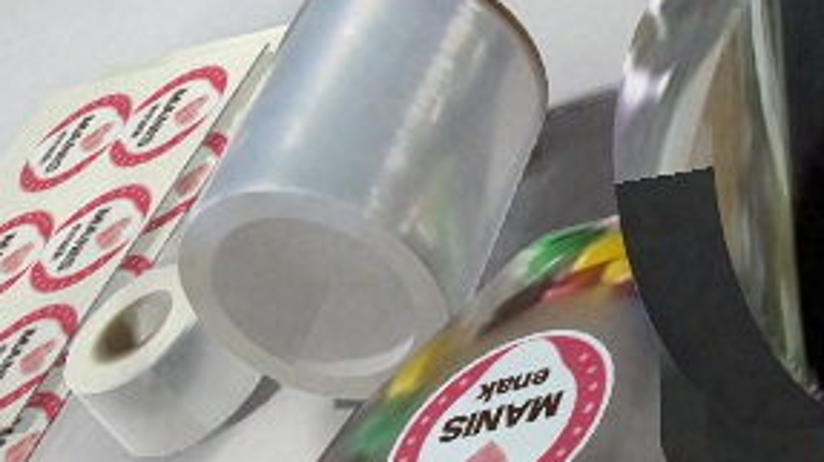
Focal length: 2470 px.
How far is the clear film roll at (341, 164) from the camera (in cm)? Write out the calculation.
Physical span ≈ 7.5 cm
Endpoints: (244, 113), (493, 243)
Span in pixels = √((493 - 244)² + (243 - 113)²) = 281 px
Distance = focal length × physical span / span in pixels = 2470 × 7.5 / 281 = 65.9 cm
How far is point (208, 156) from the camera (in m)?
0.857
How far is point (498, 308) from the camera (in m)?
0.618
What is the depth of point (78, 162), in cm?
90.5
